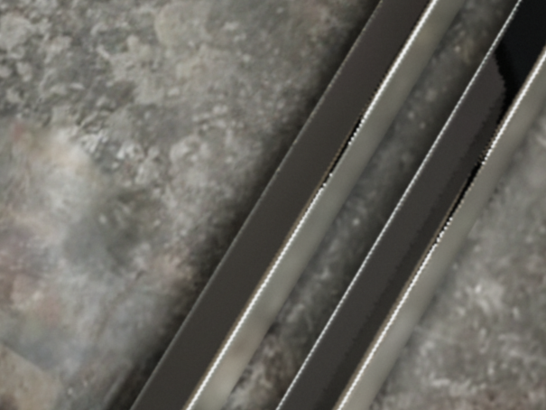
Please estimate how far the point at 461,229 lies from the metal bar @ 395,302.
a: 0.065 meters b: 0.038 meters
=> b
How much distance separates the camera from the metal bar @ 395,302?
a: 0.212 meters b: 0.472 meters c: 0.317 meters d: 0.704 meters
=> b
What's the distance to the point at 258,291 from the camera position?
a: 0.325 meters b: 0.492 meters
=> b
Check whether the distance from the camera to the point at 305,218 is below 0.7 meters.
a: Yes b: No
=> a
So how far away from us is the point at 310,182 in this picture?
a: 2.700 meters b: 0.504 meters c: 0.882 meters d: 1.543 meters
=> b
